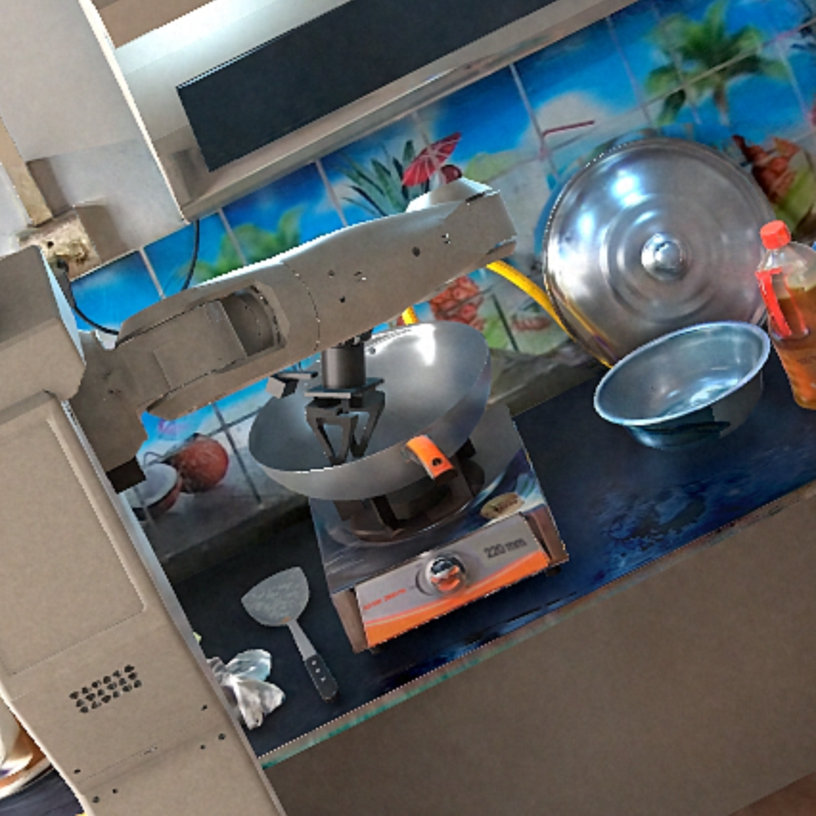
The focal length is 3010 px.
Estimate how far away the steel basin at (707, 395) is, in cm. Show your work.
Physical size ≈ 22.1 cm
Opposite edges: (612, 421), (767, 354)
Size in the image = √((767 - 612)² + (421 - 354)²) = 169 px
Distance = focal length × physical size / size in the image = 3010 × 22.1 / 169 = 393.6 cm
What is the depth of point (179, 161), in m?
3.907
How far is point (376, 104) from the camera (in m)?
4.012
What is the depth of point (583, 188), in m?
4.161
